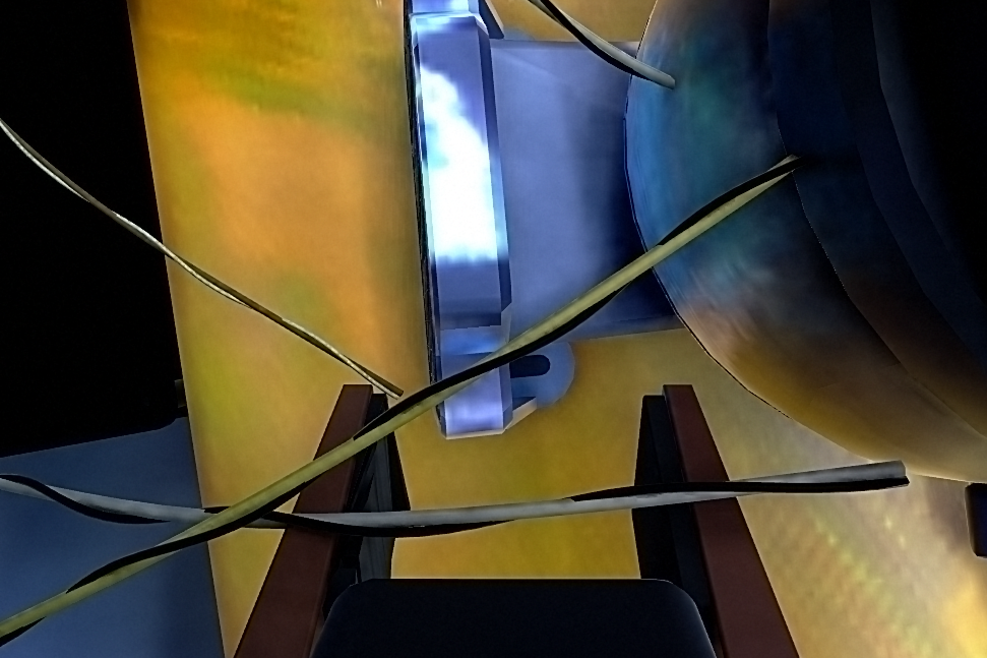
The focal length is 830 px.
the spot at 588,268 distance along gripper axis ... 4.1 centimeters
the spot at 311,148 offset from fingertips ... left 5.2 centimeters, up 0.7 centimeters, forward 10.0 centimeters
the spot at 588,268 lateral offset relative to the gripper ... right 1.3 centimeters
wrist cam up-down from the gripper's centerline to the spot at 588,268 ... up 0.8 centimeters
